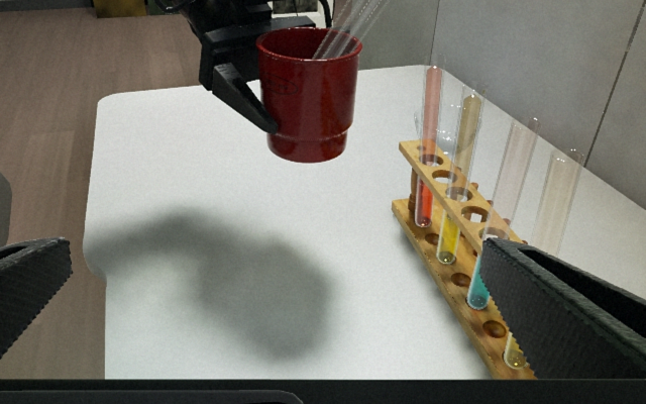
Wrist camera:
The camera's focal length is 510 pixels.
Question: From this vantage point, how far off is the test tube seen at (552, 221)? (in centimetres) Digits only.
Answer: 30.2

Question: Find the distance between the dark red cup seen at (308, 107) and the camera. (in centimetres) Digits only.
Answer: 37.8

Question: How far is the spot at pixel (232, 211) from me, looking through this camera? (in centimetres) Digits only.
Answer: 54.9

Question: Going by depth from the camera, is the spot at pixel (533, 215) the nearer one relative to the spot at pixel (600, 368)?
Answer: no

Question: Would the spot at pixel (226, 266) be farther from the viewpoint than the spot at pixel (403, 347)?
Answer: yes

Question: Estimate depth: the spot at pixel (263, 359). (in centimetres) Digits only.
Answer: 39.1

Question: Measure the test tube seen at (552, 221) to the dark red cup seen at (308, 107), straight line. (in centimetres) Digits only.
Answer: 18.5

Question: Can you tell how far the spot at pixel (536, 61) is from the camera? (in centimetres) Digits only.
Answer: 70.7

